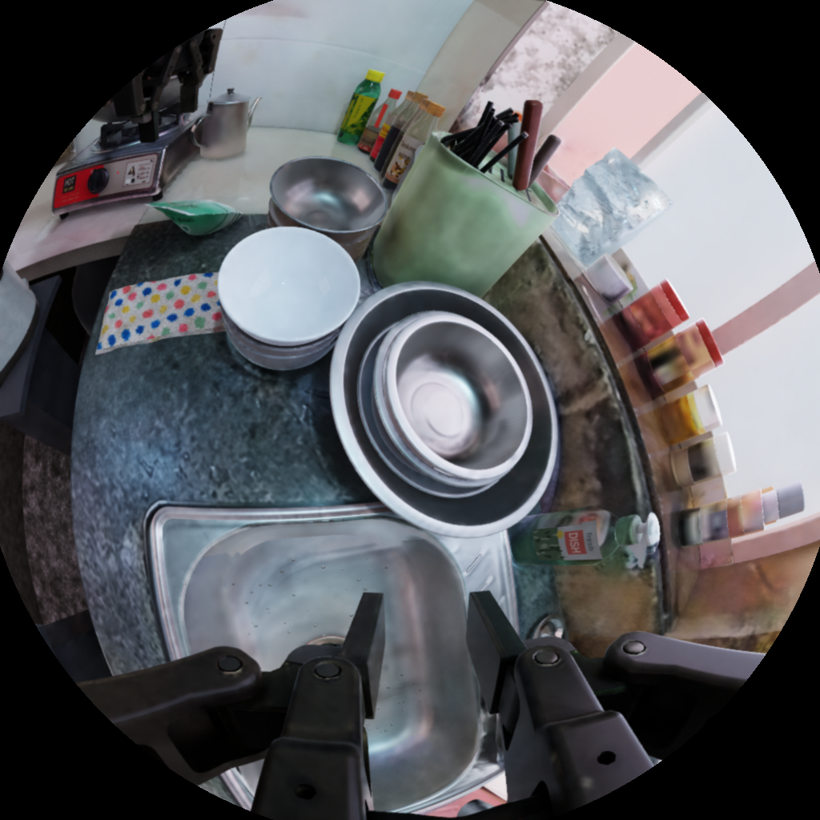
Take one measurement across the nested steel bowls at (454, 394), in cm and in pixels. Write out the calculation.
Real span ≈ 17.0 cm
Endpoints: (396, 336), (519, 459)
Span in pixels = sqrt((519 - 396)^2 + (459 - 336)^2) = 174 px
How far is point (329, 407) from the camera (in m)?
0.327
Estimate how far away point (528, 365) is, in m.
0.379
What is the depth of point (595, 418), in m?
0.318
